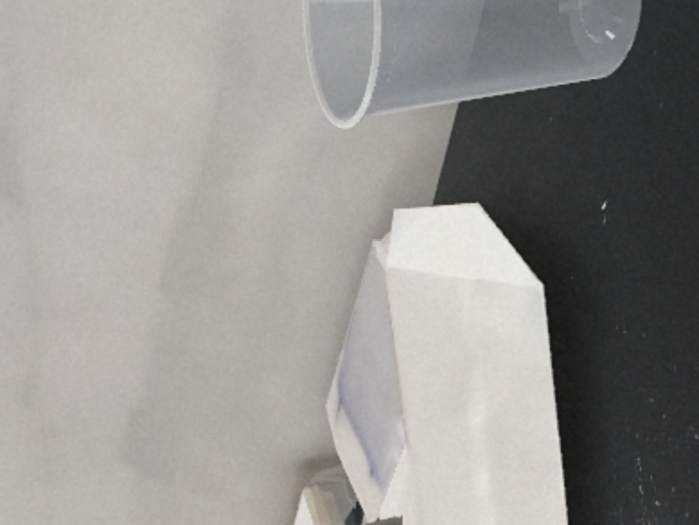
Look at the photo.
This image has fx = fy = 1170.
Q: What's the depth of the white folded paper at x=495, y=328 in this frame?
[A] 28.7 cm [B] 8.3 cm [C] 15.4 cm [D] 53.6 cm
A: D
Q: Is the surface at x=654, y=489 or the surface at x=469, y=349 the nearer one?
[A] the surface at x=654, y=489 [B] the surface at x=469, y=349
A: A
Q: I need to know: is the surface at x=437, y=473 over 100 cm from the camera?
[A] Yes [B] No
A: B
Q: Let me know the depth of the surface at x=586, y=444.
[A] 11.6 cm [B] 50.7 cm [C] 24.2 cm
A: B
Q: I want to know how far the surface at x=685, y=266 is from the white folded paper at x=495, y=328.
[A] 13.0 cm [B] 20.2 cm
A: A
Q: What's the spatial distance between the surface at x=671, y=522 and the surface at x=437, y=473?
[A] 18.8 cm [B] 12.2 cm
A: A
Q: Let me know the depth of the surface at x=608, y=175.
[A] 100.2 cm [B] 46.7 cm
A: B
